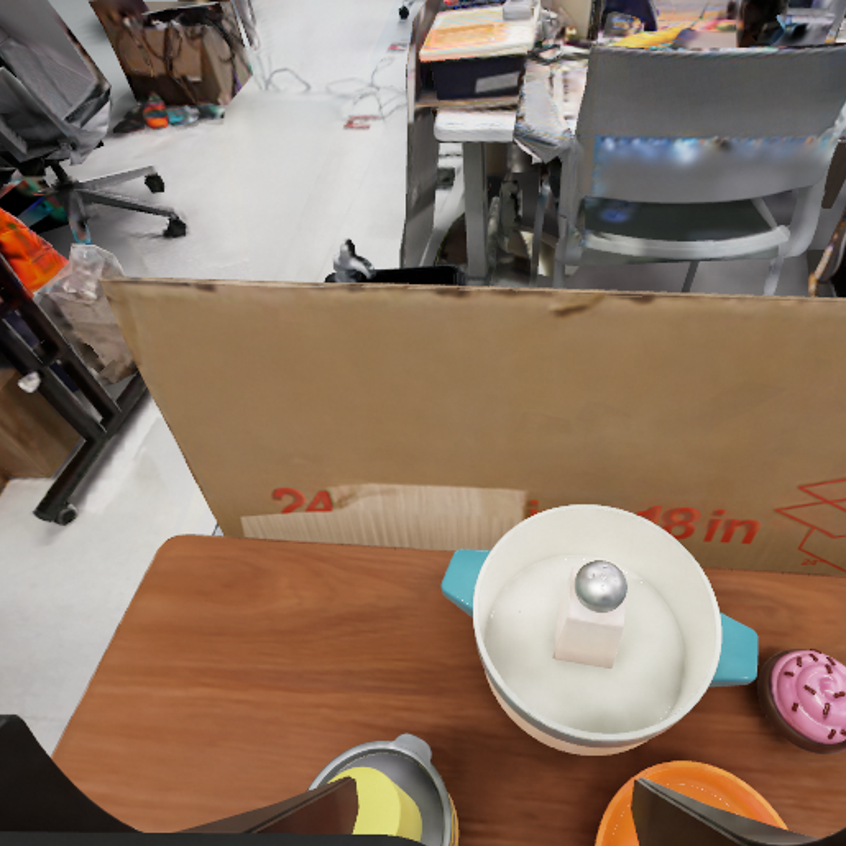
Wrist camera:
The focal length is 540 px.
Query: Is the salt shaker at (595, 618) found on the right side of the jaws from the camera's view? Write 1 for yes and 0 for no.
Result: 1
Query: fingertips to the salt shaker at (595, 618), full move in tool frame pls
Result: right 0.048 m; down 0.033 m; forward 0.123 m
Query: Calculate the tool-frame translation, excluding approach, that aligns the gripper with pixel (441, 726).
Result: left 0.032 m; down 0.106 m
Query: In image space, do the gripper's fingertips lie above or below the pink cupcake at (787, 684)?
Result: below
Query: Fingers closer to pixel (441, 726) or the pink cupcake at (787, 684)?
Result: pixel (441, 726)
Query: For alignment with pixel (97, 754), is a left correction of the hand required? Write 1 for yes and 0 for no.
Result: 1
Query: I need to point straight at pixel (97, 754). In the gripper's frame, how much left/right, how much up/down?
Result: left 0.216 m; down 0.115 m
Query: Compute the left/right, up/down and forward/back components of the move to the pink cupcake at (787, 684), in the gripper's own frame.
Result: right 0.144 m; down 0.064 m; forward 0.112 m
